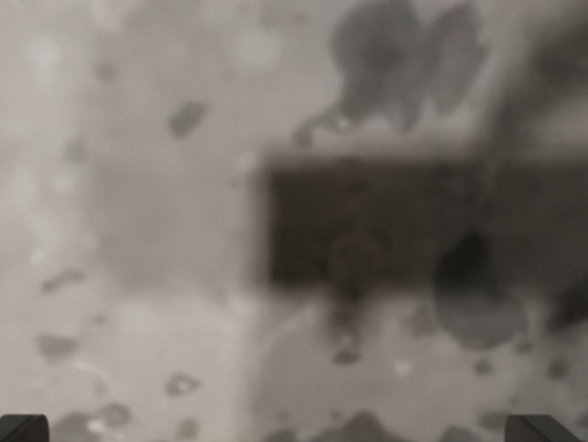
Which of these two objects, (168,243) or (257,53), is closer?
(257,53)

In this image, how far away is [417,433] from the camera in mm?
328

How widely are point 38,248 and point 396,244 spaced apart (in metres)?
0.161

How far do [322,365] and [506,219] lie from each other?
108 millimetres

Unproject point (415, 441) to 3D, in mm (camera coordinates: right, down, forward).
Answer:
(60, 109, 329)

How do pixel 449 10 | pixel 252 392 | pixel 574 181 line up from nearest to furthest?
pixel 449 10 < pixel 574 181 < pixel 252 392

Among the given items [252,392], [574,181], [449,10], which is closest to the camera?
[449,10]

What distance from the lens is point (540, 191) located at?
0.295 m

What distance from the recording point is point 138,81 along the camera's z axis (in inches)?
10.90

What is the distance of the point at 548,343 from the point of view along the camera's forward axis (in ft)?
1.037

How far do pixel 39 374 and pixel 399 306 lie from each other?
172 mm

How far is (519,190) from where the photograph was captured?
0.968 feet

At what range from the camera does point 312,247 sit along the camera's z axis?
0.982 feet

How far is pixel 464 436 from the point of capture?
0.329m

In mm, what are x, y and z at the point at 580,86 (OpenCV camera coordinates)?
(121, -57, 283)

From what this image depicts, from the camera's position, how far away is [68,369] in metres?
0.312

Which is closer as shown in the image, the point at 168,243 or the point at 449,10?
the point at 449,10

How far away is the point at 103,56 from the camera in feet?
0.897

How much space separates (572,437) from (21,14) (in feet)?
0.828

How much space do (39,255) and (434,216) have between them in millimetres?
178

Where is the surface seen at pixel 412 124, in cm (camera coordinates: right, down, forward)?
(5.1, -4.1, 28.5)

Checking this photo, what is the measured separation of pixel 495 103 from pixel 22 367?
246mm
